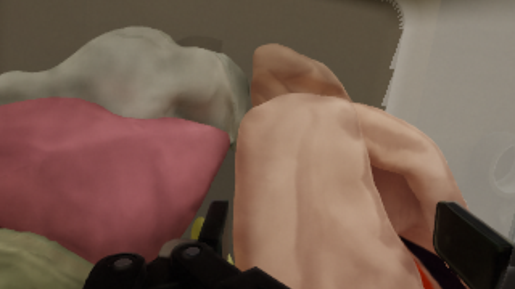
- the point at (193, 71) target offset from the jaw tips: 5.8 cm left / 5.8 cm up / 1.4 cm forward
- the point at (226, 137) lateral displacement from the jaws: 4.3 cm left
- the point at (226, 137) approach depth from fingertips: 0.7 cm
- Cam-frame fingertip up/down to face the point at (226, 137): up
